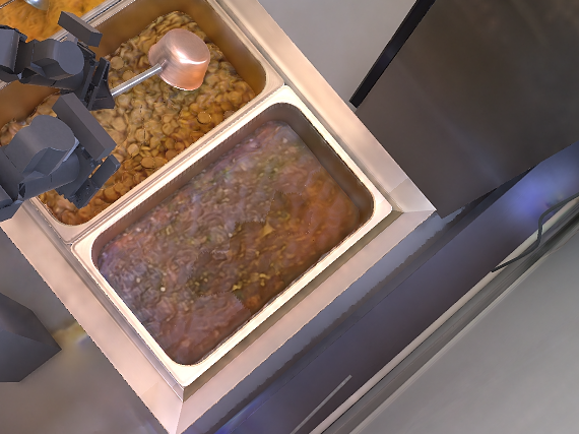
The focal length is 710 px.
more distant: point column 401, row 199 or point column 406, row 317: point column 406, row 317
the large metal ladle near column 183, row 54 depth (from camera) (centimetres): 142
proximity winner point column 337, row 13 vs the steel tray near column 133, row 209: steel tray near column 133, row 209
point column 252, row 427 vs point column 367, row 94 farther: point column 367, row 94
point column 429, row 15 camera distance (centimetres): 160
